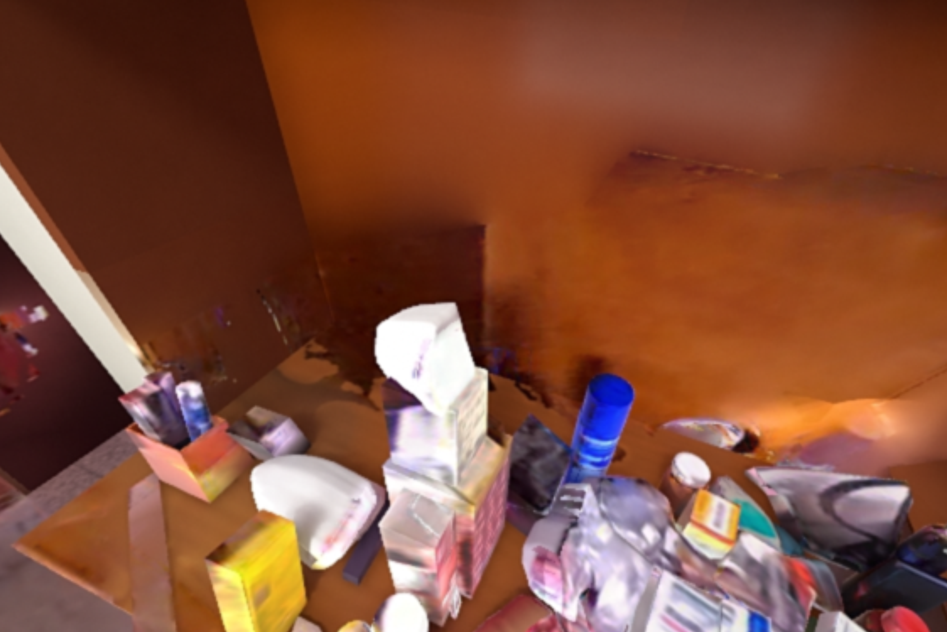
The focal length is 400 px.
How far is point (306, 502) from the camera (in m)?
0.42
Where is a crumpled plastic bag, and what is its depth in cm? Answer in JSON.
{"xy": [554, 561], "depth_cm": 37.2}
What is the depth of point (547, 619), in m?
0.38
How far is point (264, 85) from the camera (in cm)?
51.6
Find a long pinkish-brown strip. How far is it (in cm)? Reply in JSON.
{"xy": [157, 612], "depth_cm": 39.6}
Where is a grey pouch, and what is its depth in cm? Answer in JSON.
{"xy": [870, 534], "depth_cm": 42.9}
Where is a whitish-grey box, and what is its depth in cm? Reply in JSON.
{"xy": [422, 528], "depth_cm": 31.8}
